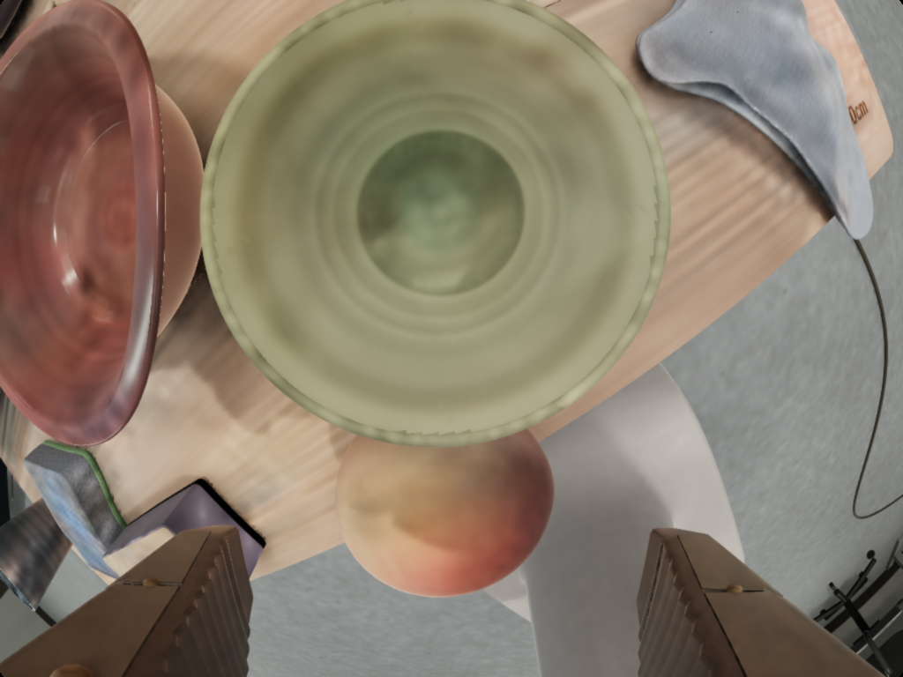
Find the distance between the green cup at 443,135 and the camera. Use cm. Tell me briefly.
11.9cm from the camera.
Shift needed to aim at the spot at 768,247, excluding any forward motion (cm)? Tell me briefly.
14.7cm right and 10.3cm up.
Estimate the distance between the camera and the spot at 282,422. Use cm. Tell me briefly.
The depth is 16.2cm.
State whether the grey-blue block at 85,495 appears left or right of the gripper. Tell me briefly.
I'd say left.
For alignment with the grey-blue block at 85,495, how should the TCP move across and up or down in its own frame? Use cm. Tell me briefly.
Shift 24.4cm left and 4.4cm down.
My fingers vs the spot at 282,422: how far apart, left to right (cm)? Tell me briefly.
From here, 7.5cm left.
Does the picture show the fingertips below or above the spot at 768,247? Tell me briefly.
In the picture, the fingertips are below the spot at 768,247.
